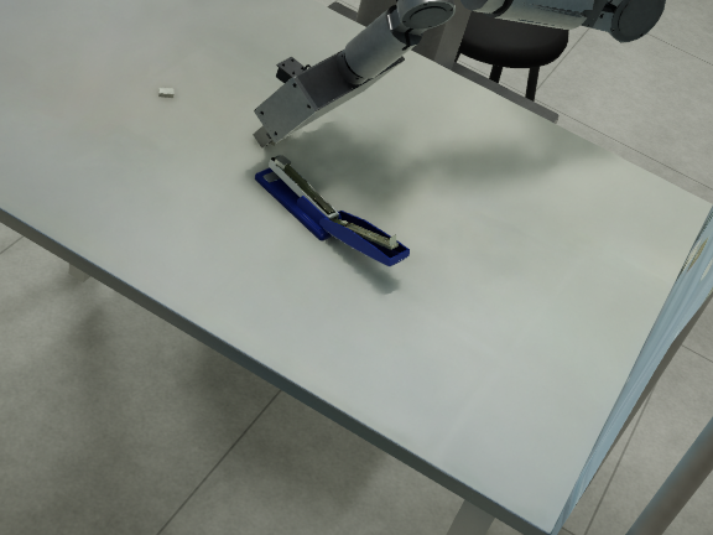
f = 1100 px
The depth at the blue stapler at [287, 180] is 1.25 meters.
The distance from the camera to the spot at pixel [568, 530] is 1.95 meters.
The depth of the spot at pixel [556, 218] is 1.36 meters.
Checking the spot at pixel [131, 126] against the spot at pixel [14, 478], the one with less depth is the spot at pixel [131, 126].
The real-world distance between the blue stapler at [287, 180] and the spot at pixel [556, 218] is approximately 0.35 meters.
As the crow flies, the spot at pixel [14, 478] to the spot at pixel [348, 499] is 0.55 meters.
The z-distance from the camera to the spot at pixel [348, 499] is 1.89 meters.
